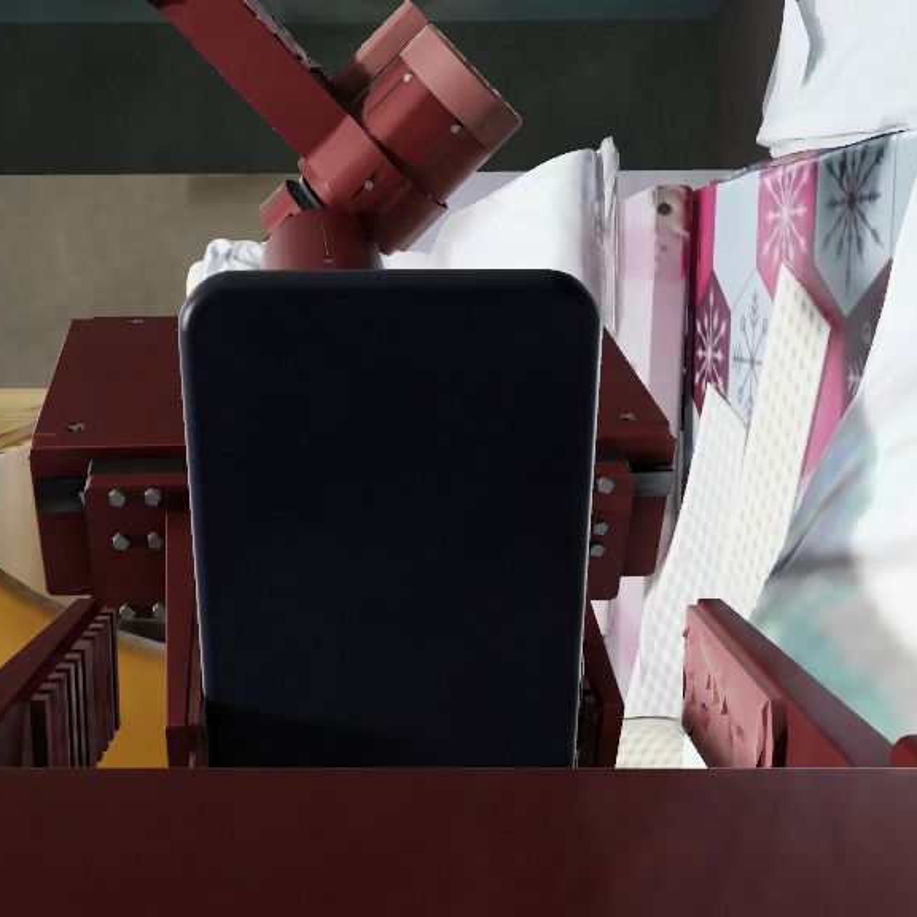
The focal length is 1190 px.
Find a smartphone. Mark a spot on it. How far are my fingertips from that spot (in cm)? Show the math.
Where the fingertips would meet: pixel (398, 665), depth ≈ 19.4 cm
Smartphone: pixel (330, 491), depth ≈ 20.8 cm
Ahead = object depth − fingertip depth = 20.8 − 19.4 = 1.4 cm
Right of the fingertips ≈ -1.2 cm
Down from the fingertips ≈ -2.8 cm
Straight-line distance = √(ahead² + right² + down²) = √(1.4² + (-1.2)² + (-2.8)²) = 3.4 cm
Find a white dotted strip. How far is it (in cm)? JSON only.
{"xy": [793, 381], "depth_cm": 64.3}
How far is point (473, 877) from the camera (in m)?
0.085
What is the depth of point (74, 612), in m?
0.185
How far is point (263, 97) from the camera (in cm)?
46.1
